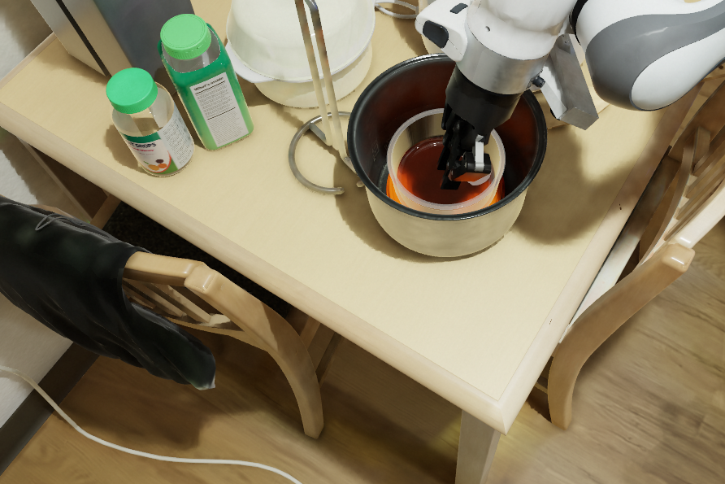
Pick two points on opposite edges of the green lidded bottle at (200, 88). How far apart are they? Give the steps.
Actual span ≈ 7.6 cm
Opposite edges: (180, 98), (234, 72)
Span in the image = √((234 − 180)² + (98 − 72)²) = 60 px
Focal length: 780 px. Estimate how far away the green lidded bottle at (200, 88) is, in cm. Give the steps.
Distance from the camera = focal length × actual span ÷ span in the image = 780 × 7.6 ÷ 60 = 98.8 cm
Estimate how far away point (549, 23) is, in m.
0.696
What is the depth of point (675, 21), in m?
0.640
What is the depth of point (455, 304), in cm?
98.9
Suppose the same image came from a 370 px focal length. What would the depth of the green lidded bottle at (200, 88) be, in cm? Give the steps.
Distance from the camera = focal length × actual span ÷ span in the image = 370 × 7.6 ÷ 60 = 46.9 cm
